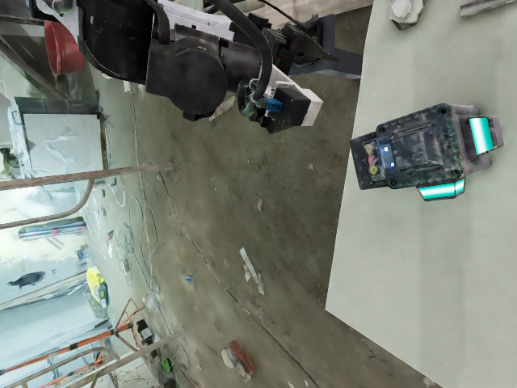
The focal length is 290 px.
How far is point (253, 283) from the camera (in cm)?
140.4
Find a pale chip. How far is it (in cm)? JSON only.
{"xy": [404, 8], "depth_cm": 37.3}
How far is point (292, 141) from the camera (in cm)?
106.6
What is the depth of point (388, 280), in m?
0.472
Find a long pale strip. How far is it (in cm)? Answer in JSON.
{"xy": [252, 269], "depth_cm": 138.2}
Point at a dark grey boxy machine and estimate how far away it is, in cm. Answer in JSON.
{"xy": [435, 145], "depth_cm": 28.7}
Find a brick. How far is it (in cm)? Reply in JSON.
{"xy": [235, 357], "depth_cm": 157.1}
